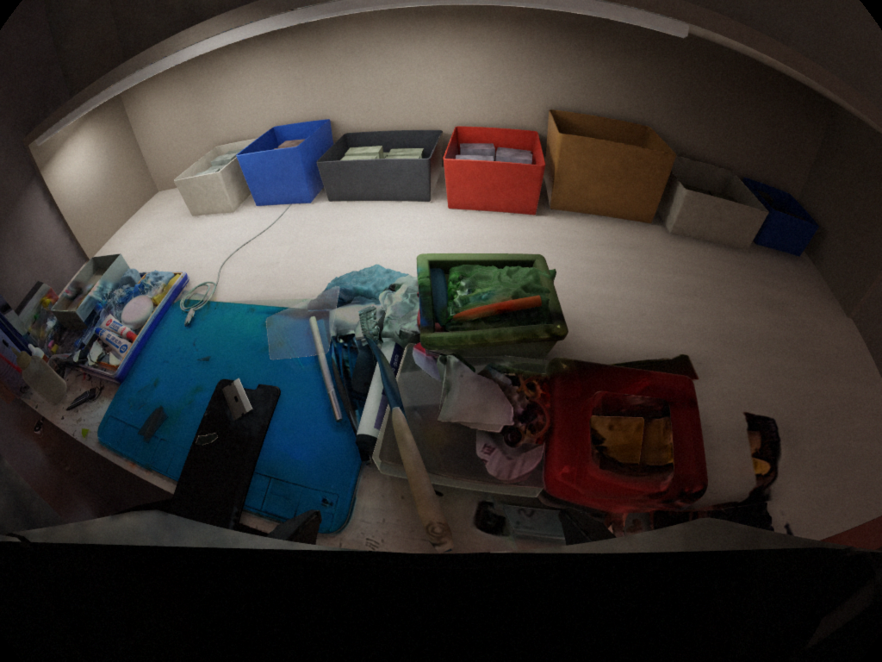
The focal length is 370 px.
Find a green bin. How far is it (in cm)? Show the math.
Location: (512, 286)
Edge pixels: (419, 306), (561, 306)
Size in the image = 561 − 419 = 142 px
Actual size ≈ 10.3 cm
Distance from the camera = focal length × actual size / size in the image = 370 × 10.3 / 142 = 26.8 cm
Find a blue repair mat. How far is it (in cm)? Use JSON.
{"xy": [293, 465], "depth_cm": 24.7}
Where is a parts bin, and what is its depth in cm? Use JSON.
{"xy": [619, 182], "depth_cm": 40.4}
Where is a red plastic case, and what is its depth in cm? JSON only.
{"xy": [644, 424], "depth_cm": 20.7}
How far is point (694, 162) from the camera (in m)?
0.443
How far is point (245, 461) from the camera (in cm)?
24.5
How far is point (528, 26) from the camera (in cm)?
36.1
